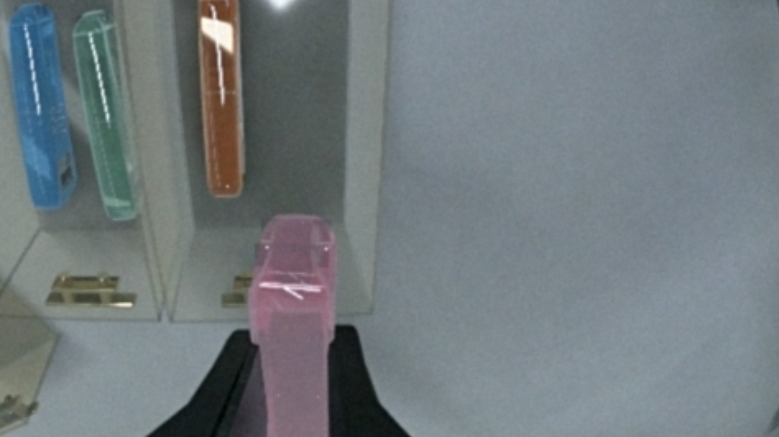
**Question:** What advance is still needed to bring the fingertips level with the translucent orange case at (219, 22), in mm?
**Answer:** 101

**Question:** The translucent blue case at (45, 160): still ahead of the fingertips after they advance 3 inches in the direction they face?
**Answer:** yes

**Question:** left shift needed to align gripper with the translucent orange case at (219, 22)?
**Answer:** yes

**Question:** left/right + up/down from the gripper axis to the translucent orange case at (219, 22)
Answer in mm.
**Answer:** left: 34; up: 84

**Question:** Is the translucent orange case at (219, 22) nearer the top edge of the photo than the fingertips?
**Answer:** yes

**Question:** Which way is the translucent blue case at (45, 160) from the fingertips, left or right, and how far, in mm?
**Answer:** left: 110

